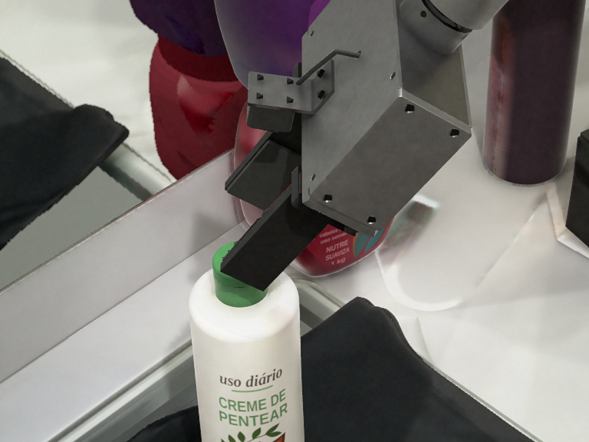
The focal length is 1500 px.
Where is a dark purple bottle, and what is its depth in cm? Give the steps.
Location: (540, 137)
Edge pixels: (487, 84), (574, 95)
Size in the image = √((574 − 487)² + (95 − 84)²) = 88 px
Physical size ≈ 6.9 cm
Distance = focal length × physical size ÷ size in the image = 1500 × 6.9 ÷ 88 = 117.6 cm
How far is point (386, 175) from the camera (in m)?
0.734
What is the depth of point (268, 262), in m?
0.821
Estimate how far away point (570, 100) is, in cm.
119.9
